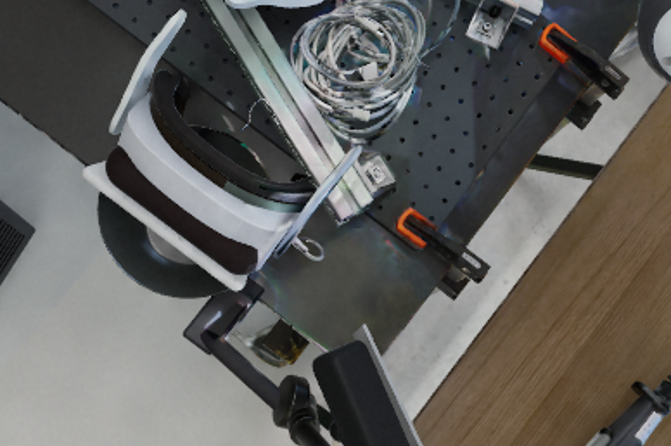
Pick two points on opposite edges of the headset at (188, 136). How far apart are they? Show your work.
Actual span ≈ 20.3 cm
Edges: (126, 89), (305, 224)
Apparent span = √((305 − 126)² + (224 − 89)²) = 224 px
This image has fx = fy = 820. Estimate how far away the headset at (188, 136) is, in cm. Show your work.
Distance from the camera = focal length × actual span ÷ apparent span = 820 × 20.3 ÷ 224 = 74.3 cm
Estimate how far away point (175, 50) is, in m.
0.869
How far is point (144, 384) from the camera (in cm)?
160.7
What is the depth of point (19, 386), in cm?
157.9
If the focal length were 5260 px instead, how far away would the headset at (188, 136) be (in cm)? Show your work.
Distance from the camera = focal length × actual span ÷ apparent span = 5260 × 20.3 ÷ 224 = 476.7 cm
